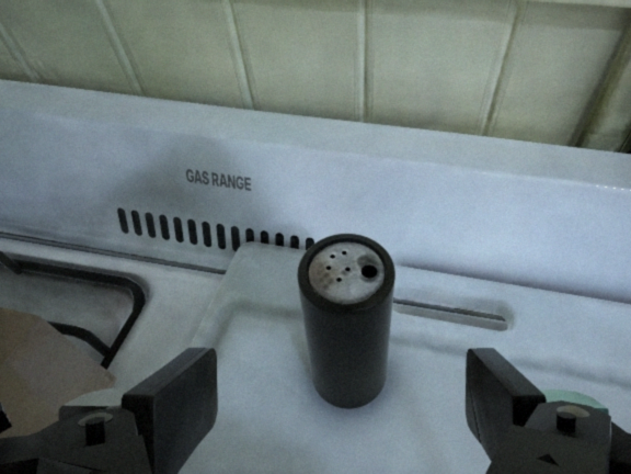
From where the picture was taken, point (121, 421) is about 3.2 inches away.
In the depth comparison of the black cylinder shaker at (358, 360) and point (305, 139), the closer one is the black cylinder shaker at (358, 360).
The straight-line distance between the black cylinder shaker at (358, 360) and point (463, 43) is 7.5 inches.
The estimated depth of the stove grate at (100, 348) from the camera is 11.6 inches.
